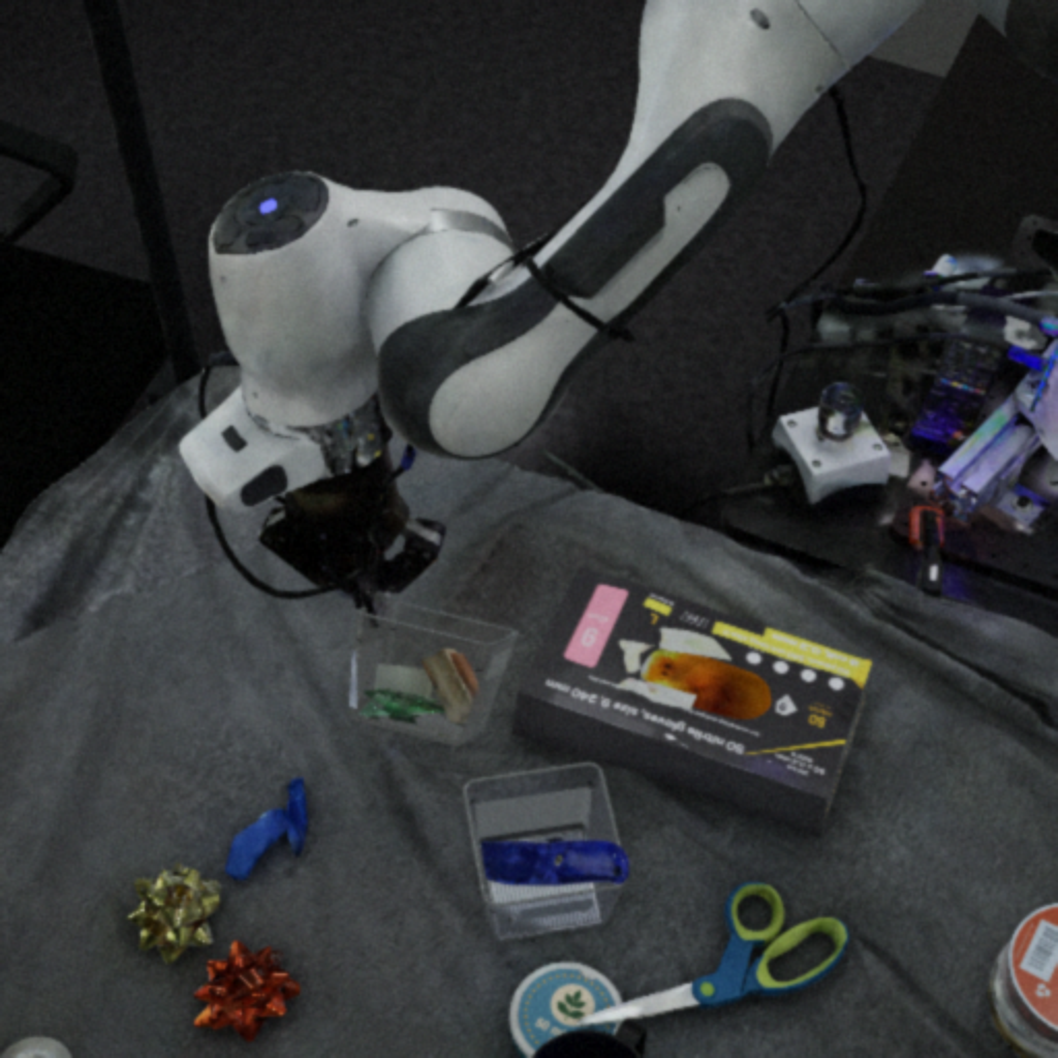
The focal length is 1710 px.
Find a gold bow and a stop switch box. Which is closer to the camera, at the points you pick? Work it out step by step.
Gold bow: at (170, 924), depth ≈ 119.2 cm
Stop switch box: at (844, 470), depth ≈ 143.5 cm
Compare the depths: 119.2 < 143.5
Closer: gold bow
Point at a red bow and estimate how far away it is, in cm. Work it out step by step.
Pixel: (234, 997)
Edge pixels: (235, 1029), (261, 948)
Size in the image = sqrt((261 - 235)^2 + (1029 - 948)^2) = 85 px
Real size ≈ 5.5 cm
Distance from the camera = focal length * real size / size in the image = 1710 * 5.5 / 85 = 110.6 cm
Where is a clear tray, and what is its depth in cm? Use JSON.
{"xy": [418, 674], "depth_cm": 116.7}
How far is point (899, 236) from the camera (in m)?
1.704
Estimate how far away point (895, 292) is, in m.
1.595
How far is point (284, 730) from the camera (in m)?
1.323
